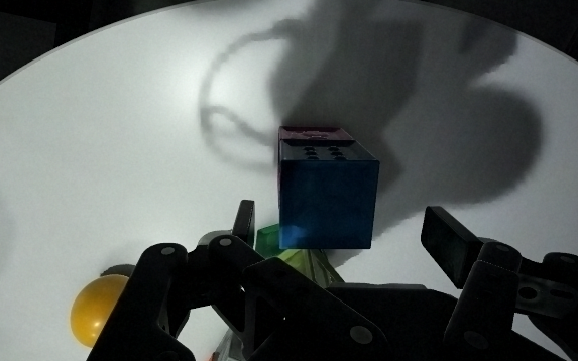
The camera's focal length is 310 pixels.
distant one of the blue block at [336, 183], the spot at pixel [314, 74]: spot at pixel [314, 74]
the spot at pixel [299, 221] depth from viewpoint (centimetres): 18.1
d(the spot at pixel [271, 296], the blue block at [336, 183]) (centimetres): 9.9
the pink block at [310, 133] depth from viewpoint (centimetres): 24.6
distance from camera to the spot at pixel [577, 23] (centimetres): 92.3
measured depth of the spot at pixel [524, 88] (centimetres): 26.5
